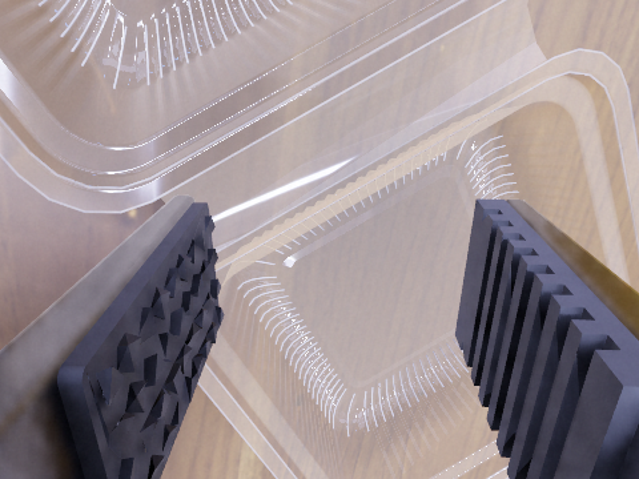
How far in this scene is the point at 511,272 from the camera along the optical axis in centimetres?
5.4

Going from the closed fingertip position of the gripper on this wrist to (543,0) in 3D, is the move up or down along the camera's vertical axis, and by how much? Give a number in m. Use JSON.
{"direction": "up", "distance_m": 0.082}

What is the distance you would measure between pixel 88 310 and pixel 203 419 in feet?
0.511

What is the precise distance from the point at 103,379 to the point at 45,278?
0.124 metres

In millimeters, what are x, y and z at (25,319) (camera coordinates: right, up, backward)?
(-94, -26, -144)

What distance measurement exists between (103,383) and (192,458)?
0.565 feet

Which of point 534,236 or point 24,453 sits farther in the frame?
point 534,236

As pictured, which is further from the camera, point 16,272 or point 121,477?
point 16,272

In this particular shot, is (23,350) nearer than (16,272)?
Yes

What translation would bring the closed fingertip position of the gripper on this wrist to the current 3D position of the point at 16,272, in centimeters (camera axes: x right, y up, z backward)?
(-9.6, -0.5, -6.5)

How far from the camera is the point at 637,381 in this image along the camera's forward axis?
0.033m

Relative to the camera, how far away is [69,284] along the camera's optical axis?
144 mm

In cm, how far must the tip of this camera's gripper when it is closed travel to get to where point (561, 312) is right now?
3.6

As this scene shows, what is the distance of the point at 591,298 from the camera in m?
0.043

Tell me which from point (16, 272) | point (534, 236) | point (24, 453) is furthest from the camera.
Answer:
point (16, 272)

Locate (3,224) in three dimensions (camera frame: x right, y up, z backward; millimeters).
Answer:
(-92, 4, -131)

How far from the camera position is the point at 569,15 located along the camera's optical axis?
155 mm

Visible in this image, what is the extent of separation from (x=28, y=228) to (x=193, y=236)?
10.0 centimetres

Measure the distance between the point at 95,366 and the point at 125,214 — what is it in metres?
0.113

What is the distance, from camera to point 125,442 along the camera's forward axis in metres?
0.042

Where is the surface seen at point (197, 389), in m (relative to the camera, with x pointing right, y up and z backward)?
(-0.046, -0.057, -0.174)

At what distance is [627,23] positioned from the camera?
0.163m

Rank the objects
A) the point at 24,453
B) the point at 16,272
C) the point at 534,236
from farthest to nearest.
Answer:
the point at 16,272 → the point at 534,236 → the point at 24,453

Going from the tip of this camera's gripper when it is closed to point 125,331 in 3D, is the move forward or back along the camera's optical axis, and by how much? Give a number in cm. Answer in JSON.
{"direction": "back", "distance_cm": 3.1}

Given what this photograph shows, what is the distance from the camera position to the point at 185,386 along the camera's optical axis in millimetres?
59

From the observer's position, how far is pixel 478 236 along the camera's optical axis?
0.216 ft
